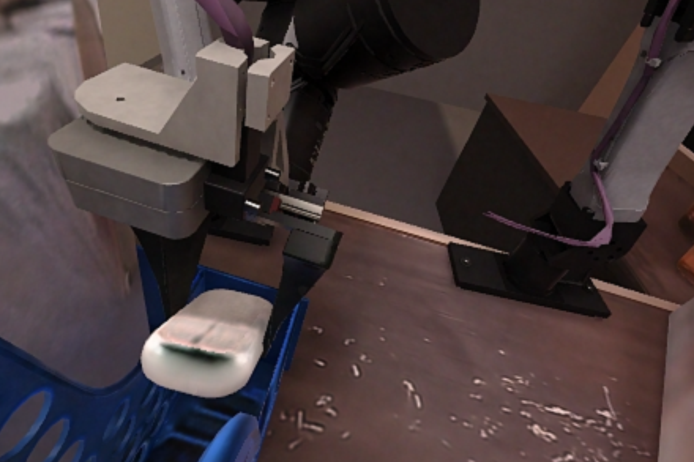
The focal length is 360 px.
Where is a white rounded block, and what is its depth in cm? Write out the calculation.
Pixel: (212, 353)
Opposite edges: (157, 329), (260, 354)
Apparent size = √((260 − 157)² + (354 − 329)²) = 106 px
Real size ≈ 5.9 cm
Depth = focal length × real size / apparent size = 360 × 5.9 / 106 = 20.0 cm
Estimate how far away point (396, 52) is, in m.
0.136
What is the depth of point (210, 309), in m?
0.233
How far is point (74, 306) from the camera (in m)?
0.210
